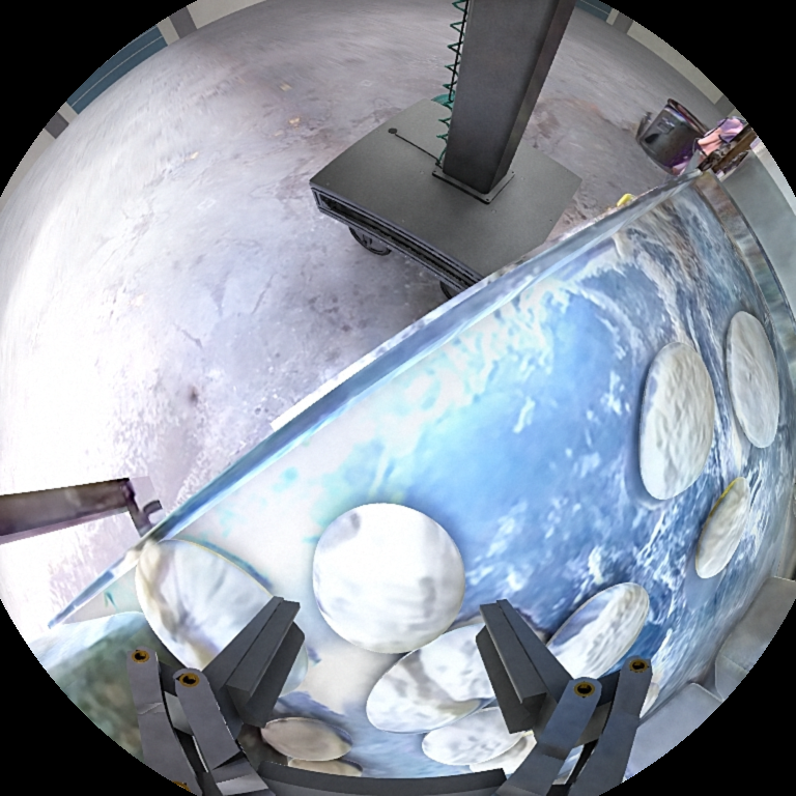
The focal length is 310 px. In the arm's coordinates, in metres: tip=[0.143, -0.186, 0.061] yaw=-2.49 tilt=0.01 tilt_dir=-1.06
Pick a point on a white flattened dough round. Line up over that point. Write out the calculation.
White flattened dough round: at (737, 339)
Where the gripper would land: (390, 604)
Error right in the picture ≈ 0.312 m
Error up in the picture ≈ 0.154 m
Picture right, in the arm's axes = (cos(yaw), sin(yaw)) = (cos(-2.49), sin(-2.49)) = (-0.795, -0.606)
Picture up, in the arm's axes = (-sin(yaw), cos(yaw)) = (0.606, -0.795)
Move = error right · picture right + error up · picture up = 0.312 · (-0.795, -0.606) + 0.154 · (0.606, -0.795) = (-0.155, -0.312) m
Goal = tip + move = (0.143, -0.186) + (-0.155, -0.312) = (-0.012, -0.498) m
Length of the move = √((-0.155)² + (-0.312)²) = 0.348 m
Lined up to begin with (within 0.02 m)? 0.348 ≥ 0.02, so no
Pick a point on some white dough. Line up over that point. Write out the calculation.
White dough: at (714, 542)
Where the gripper would land: (390, 604)
Error right in the picture ≈ 0.257 m
Error up in the picture ≈ -0.016 m (measured in the arm's xy plane; from this camera angle, the point appears above the landing spot)
Picture right, in the arm's axes = (cos(yaw), sin(yaw)) = (cos(-2.49), sin(-2.49)) = (-0.795, -0.606)
Picture up, in the arm's axes = (-sin(yaw), cos(yaw)) = (0.606, -0.795)
Move = error right · picture right + error up · picture up = 0.257 · (-0.795, -0.606) + (-0.016) · (0.606, -0.795) = (-0.214, -0.143) m
Goal = tip + move = (0.143, -0.186) + (-0.214, -0.143) = (-0.071, -0.329) m
Length of the move = √((-0.214)² + (-0.143)²) = 0.257 m
Lined up to begin with (within 0.02 m)? 0.257 ≥ 0.02, so no
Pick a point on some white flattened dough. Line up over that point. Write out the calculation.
White flattened dough: at (667, 427)
Where the gripper would land: (390, 604)
Error right in the picture ≈ 0.175 m
Error up in the picture ≈ 0.081 m
Picture right, in the arm's axes = (cos(yaw), sin(yaw)) = (cos(-2.49), sin(-2.49)) = (-0.795, -0.606)
Picture up, in the arm's axes = (-sin(yaw), cos(yaw)) = (0.606, -0.795)
Move = error right · picture right + error up · picture up = 0.175 · (-0.795, -0.606) + 0.081 · (0.606, -0.795) = (-0.090, -0.170) m
Goal = tip + move = (0.143, -0.186) + (-0.090, -0.170) = (0.053, -0.356) m
Length of the move = √((-0.090)² + (-0.170)²) = 0.192 m
Lined up to begin with (within 0.02 m)? 0.192 ≥ 0.02, so no
